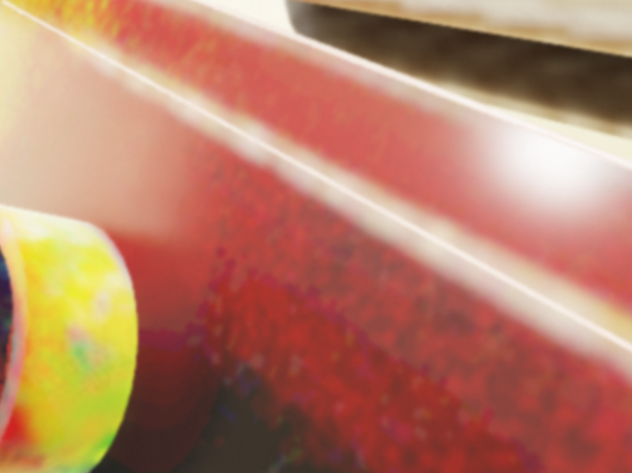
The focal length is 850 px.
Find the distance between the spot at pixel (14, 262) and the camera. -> 0.237 m from the camera.
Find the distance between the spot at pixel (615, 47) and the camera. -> 0.184 m from the camera.
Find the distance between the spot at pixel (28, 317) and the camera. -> 0.227 m from the camera.
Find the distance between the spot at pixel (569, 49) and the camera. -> 0.237 m from the camera.
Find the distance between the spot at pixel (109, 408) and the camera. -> 0.246 m from the camera.
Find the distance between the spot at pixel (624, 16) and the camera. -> 0.164 m from the camera.
